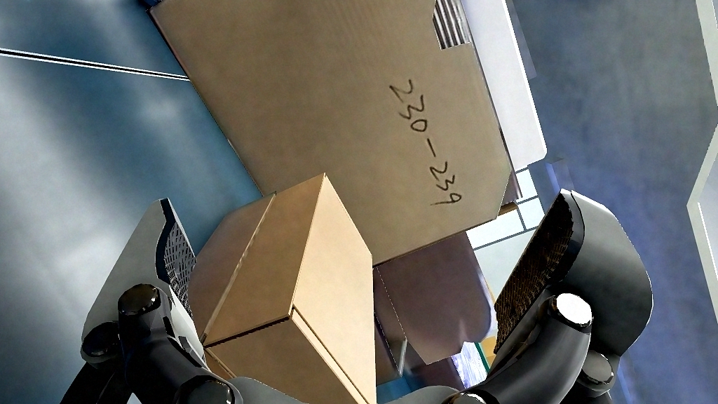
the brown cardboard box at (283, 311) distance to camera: 0.183 m.
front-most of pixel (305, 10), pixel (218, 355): Pixel (218, 355).
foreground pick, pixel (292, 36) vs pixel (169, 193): Pixel (169, 193).
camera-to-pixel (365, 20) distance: 0.373 m.
